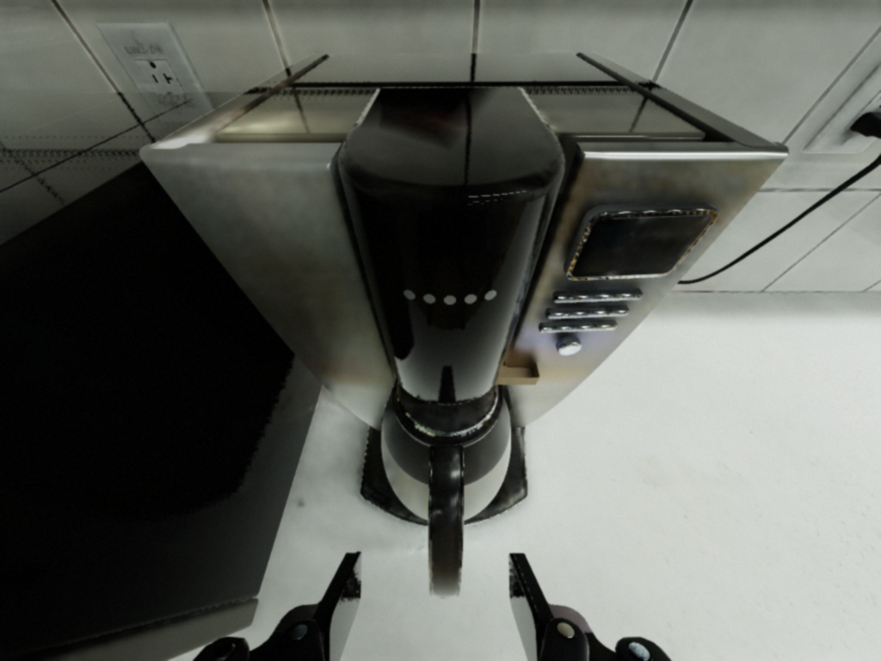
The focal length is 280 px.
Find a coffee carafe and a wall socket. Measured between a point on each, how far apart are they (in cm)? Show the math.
Coffee carafe: pixel (425, 464), depth: about 20.9 cm
Wall socket: pixel (822, 139), depth: about 34.4 cm
Offset in the image plane: about 59.2 cm
Depth offset = 34.4 - 20.9 = 13.5 cm
Straight-line distance = sqrt(offset in the image plane^2 + depth offset^2) = sqrt(59.2^2 + 13.5^2) = 60.7 cm
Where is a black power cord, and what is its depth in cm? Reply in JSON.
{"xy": [760, 244], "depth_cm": 38.3}
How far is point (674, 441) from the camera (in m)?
0.381
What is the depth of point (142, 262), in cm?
16.2
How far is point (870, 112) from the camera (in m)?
0.321
